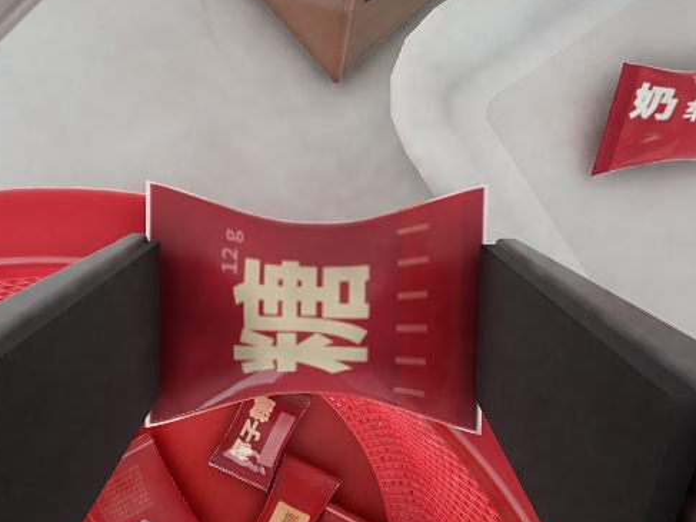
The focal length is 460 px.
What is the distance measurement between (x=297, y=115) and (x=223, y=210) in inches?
6.89

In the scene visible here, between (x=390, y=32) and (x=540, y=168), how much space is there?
13.8 cm

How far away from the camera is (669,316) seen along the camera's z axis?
5.91 inches

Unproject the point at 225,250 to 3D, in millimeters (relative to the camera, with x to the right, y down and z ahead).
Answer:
(-22, -2, 80)

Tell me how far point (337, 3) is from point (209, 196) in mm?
114

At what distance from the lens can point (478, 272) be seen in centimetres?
8.7

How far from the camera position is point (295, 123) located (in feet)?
0.800

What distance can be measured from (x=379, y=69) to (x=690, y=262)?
16.7 centimetres

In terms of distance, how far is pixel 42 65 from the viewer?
0.233 m

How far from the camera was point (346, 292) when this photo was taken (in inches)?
3.00

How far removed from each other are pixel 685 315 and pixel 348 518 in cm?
17.5

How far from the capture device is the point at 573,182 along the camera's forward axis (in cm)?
14.8

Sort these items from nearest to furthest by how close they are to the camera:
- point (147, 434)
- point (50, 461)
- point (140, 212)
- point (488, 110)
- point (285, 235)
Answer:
point (50, 461) < point (285, 235) < point (140, 212) < point (488, 110) < point (147, 434)

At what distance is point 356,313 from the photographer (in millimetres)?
76

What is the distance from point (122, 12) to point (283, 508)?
0.270m

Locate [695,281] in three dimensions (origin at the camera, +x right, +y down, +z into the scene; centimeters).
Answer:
(10.7, 0.7, 15.1)

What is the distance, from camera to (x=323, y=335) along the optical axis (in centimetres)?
7.6

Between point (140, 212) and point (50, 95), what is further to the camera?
point (50, 95)

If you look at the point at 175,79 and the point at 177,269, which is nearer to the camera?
the point at 177,269

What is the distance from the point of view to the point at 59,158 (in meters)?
0.233

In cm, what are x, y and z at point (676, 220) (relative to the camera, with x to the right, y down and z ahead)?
(10.0, -1.2, 15.0)

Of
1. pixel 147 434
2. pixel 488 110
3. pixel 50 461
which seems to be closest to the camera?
pixel 50 461

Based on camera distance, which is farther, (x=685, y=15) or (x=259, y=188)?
(x=259, y=188)
